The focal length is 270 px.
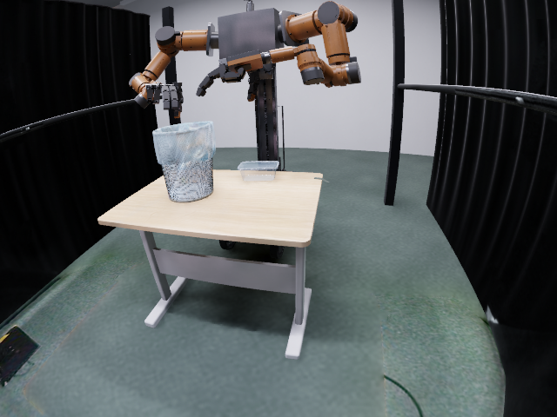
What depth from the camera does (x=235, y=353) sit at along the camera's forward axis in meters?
1.055

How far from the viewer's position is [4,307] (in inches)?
37.97

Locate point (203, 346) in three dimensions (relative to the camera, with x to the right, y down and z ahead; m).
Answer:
(-0.335, 0.613, 1.084)

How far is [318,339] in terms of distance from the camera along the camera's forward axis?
43.84 inches

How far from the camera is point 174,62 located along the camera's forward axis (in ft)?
7.203

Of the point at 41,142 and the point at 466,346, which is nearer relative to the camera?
the point at 466,346

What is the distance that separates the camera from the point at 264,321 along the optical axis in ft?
4.009

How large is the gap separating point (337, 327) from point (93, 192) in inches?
73.95

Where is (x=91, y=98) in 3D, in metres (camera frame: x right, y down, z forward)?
(-1.382, -0.815, 1.591)

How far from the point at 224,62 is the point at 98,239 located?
67.47 inches

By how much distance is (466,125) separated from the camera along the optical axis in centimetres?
140.1

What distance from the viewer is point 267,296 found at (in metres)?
1.381

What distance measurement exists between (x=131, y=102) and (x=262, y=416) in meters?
2.126

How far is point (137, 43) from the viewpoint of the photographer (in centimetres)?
193.9

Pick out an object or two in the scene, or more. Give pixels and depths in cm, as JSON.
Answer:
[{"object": "clear plastic container", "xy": [265, 175], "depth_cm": 116.1}, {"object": "pale blue bin liner bag", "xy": [173, 141], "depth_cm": 87.0}]

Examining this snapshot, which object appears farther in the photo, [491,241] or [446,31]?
[446,31]

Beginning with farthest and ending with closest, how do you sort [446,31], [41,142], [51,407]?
[446,31] → [41,142] → [51,407]

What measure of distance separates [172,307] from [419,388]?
3.995ft
